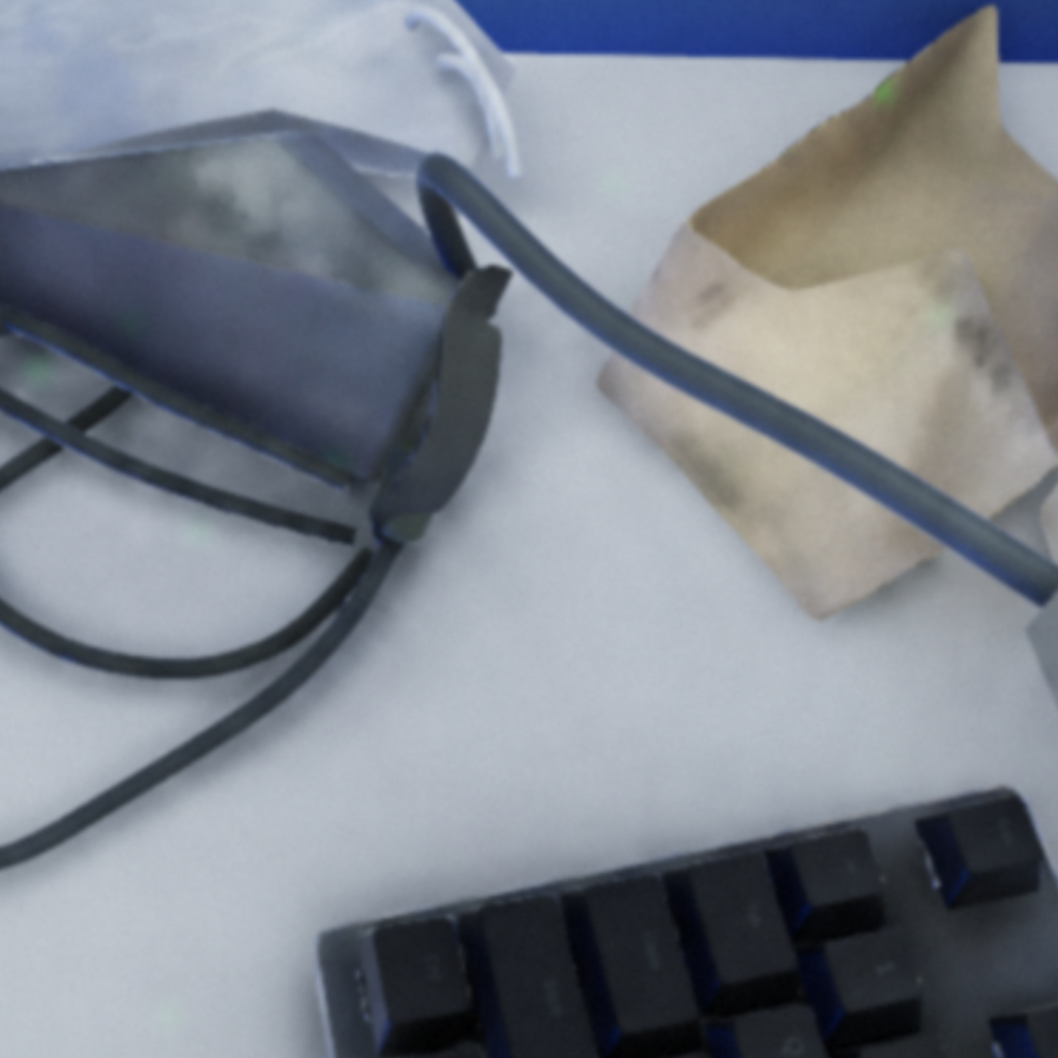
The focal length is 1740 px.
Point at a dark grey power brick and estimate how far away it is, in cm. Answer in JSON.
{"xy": [258, 300], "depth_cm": 36.2}
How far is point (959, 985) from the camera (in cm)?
31.3
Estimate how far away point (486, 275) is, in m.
0.348
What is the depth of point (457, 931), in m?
0.322
